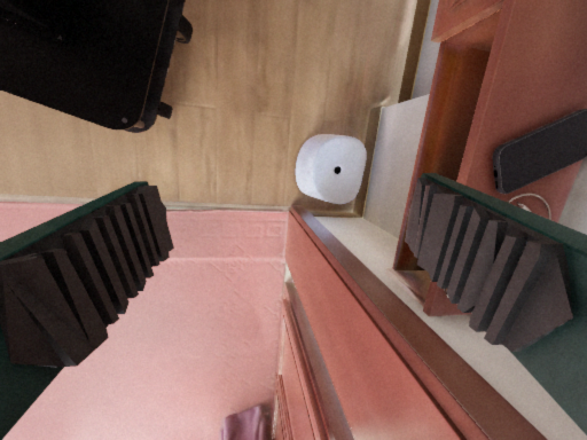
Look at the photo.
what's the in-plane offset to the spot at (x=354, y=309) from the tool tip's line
Jog 12.9 cm to the right and 33.1 cm down.
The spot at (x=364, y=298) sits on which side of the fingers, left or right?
Easy: right.
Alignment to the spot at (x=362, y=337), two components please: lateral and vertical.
Go 13.4 cm to the right and 35.0 cm down.
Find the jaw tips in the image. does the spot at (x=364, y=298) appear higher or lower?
The spot at (x=364, y=298) is lower in the image.
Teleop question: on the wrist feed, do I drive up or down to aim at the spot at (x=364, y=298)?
Go down to aim at the spot at (x=364, y=298).
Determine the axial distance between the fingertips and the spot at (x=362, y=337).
23.0 cm more.
